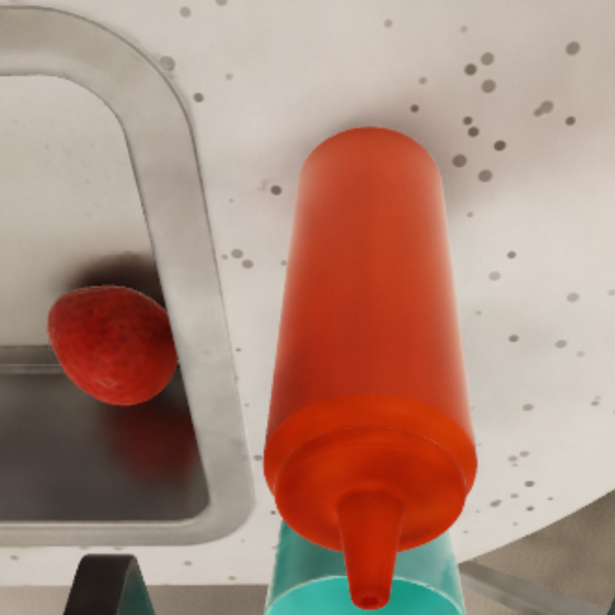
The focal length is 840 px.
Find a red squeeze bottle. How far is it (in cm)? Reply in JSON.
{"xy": [378, 431], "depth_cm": 11.9}
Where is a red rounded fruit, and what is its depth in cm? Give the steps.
Position in the image: (130, 355)
Edges: (98, 286), (127, 405)
Span in the image = sqrt((127 - 98)^2 + (405 - 286)^2) = 122 px
Real span: about 4.1 cm
Depth = focal length * real span / span in the image = 840 * 4.1 / 122 = 28.2 cm
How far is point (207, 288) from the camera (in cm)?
21.2
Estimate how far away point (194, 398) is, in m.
0.24
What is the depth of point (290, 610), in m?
0.21
